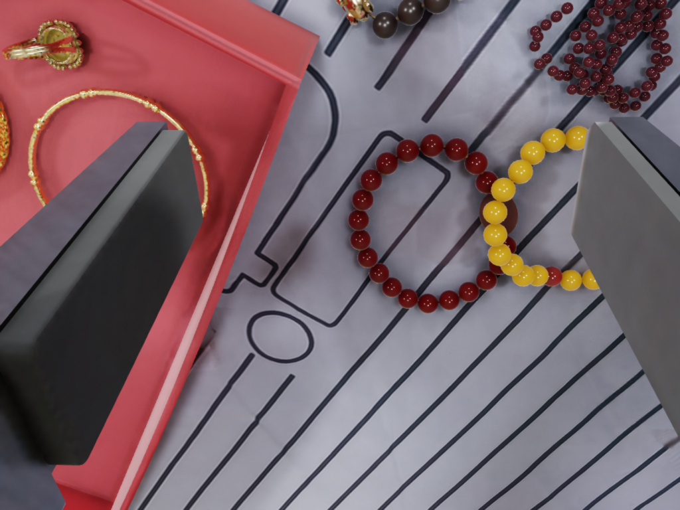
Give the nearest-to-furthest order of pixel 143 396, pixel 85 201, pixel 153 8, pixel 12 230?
pixel 85 201 → pixel 153 8 → pixel 12 230 → pixel 143 396

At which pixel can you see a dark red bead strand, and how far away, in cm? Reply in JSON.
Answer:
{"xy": [614, 97], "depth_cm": 17.3}

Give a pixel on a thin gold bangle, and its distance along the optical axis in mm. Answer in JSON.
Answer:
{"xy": [206, 203], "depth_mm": 199}

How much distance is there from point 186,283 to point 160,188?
0.521ft

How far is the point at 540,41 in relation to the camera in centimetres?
16.8

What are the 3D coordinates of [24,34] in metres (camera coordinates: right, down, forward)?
(-0.097, -0.068, 0.178)

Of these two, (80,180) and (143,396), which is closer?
(80,180)

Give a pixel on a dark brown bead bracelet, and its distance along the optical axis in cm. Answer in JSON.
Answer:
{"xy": [354, 8], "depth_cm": 16.4}

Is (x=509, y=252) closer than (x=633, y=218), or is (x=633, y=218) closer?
(x=633, y=218)

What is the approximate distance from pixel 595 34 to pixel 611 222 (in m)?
0.120

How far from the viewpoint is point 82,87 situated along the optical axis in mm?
185

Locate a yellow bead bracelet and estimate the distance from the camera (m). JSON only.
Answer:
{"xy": [553, 275], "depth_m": 0.207}

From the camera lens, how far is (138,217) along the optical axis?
6.1 centimetres

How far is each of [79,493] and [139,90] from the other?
20.6 cm

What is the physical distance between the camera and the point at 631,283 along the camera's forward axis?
61 millimetres

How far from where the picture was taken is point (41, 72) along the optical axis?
0.184 metres

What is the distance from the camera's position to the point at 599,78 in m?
0.168

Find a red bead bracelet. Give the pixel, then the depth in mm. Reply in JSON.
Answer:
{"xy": [484, 180], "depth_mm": 191}

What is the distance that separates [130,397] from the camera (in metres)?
0.251

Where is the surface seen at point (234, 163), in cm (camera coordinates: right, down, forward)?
(-3.6, -3.1, 19.5)

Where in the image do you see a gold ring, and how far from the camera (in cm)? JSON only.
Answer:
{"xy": [58, 42], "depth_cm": 16.2}

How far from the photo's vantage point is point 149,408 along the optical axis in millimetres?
254
